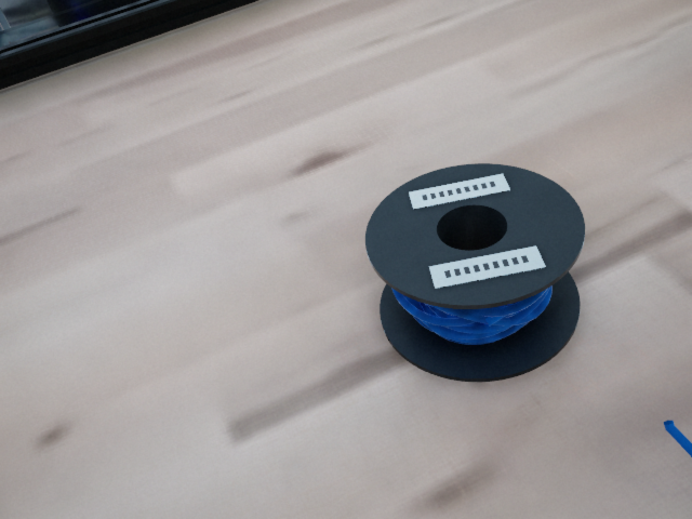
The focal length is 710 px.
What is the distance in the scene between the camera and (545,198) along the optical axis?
0.784 feet

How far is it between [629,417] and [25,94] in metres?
0.412

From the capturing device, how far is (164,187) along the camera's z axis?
0.352 m

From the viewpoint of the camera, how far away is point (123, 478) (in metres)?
0.230

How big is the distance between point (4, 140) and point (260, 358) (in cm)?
25.7

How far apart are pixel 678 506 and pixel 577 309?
0.074 m

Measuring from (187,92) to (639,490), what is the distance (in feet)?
1.080

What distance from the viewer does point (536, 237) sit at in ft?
0.741

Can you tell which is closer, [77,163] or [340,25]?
[77,163]

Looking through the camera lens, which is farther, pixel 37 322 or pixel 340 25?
pixel 340 25

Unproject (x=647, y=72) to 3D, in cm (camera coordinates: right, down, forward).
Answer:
(14.9, -9.2, 35.2)

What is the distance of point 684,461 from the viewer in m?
0.201

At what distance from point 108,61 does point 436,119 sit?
0.808 feet

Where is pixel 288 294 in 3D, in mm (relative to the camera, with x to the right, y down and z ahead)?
(-23, 14, 280)

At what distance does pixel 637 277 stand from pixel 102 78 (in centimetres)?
35.3

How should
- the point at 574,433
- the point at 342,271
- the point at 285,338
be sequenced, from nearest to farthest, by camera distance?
the point at 574,433
the point at 285,338
the point at 342,271

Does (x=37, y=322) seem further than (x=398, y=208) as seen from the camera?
Yes

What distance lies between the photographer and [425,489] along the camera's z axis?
0.685 feet

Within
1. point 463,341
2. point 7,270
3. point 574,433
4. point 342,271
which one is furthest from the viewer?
point 7,270

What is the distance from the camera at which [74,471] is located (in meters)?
0.235

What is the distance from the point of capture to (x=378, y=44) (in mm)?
426

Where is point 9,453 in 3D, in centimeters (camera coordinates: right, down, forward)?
(-11.6, 6.7, 24.5)

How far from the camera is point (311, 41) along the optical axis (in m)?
0.445
